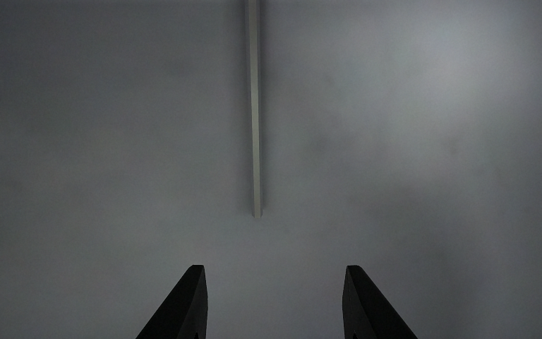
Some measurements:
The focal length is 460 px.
### What's the camera depth reading for the spot at column 248, row 83 in centimetres?
17.2 centimeters

### Depth check: which is nearer the camera, the spot at column 183, row 318 or the spot at column 258, row 114?
the spot at column 183, row 318

### Which one is closer to the lens, the spot at column 255, row 56 or the spot at column 389, row 323, in this image?
the spot at column 389, row 323

